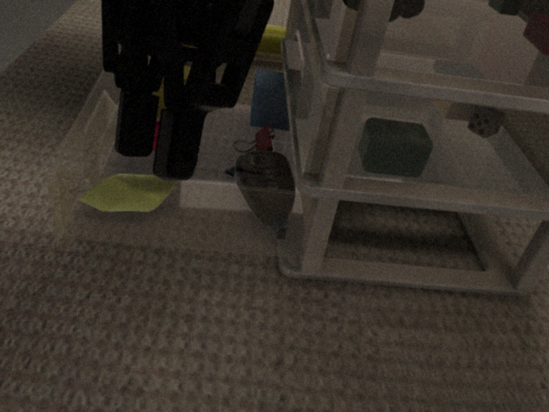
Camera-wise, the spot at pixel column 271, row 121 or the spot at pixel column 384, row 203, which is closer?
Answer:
the spot at pixel column 384, row 203
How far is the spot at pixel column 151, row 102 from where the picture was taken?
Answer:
12.4 in
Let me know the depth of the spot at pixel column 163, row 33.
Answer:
10.2 in
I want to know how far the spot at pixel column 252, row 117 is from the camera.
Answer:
16.8 in
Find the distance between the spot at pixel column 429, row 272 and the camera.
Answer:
12.7 in
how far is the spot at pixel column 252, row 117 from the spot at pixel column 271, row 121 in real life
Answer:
0.6 in
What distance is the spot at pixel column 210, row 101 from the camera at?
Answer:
10.0 in
